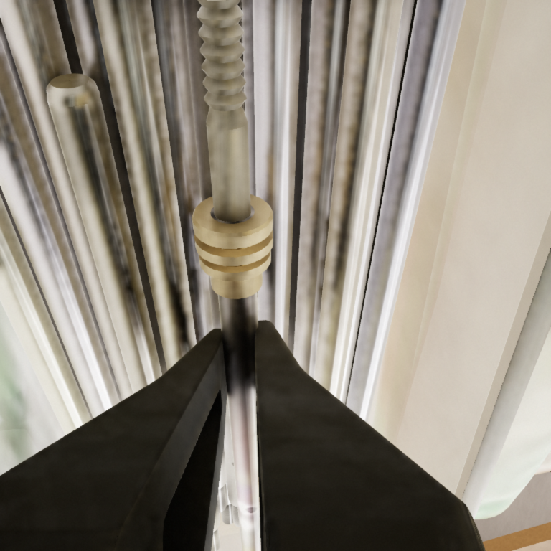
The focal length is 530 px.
Operator: Depth estimate for the spot at (168,478), please.
Robot: roughly 6.8 cm
Operator: Work out how far the silver rod located at (231,228) is from the camera's viewpoint.
Robot: roughly 9.1 cm
Operator: If you measured from the camera, would the spot at (352,215) or the spot at (180,0) be closer?
Robot: the spot at (180,0)
Operator: depth of the spot at (120,97)
Robot: roughly 8.1 cm
Operator: What distance is the spot at (251,213) from the camera at?
Robot: roughly 9.5 cm
